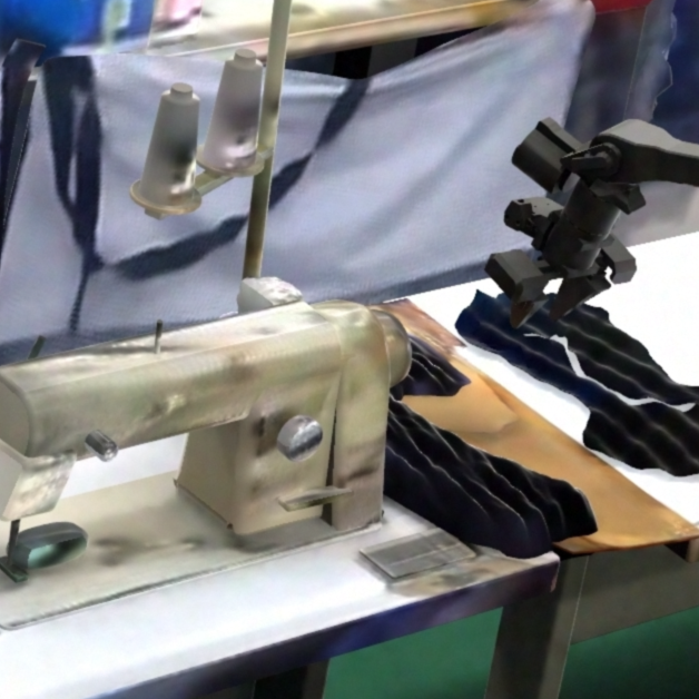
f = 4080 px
(1) dist the spot at x=646, y=348 to the spot at x=218, y=519, in m?
Solution: Approximately 0.71 m.
(2) please estimate depth for the spot at x=218, y=519
In m, please.
Solution: Approximately 4.20 m.
(3) Say the depth of the spot at x=632, y=171. In m, please.
Solution: Approximately 4.39 m.
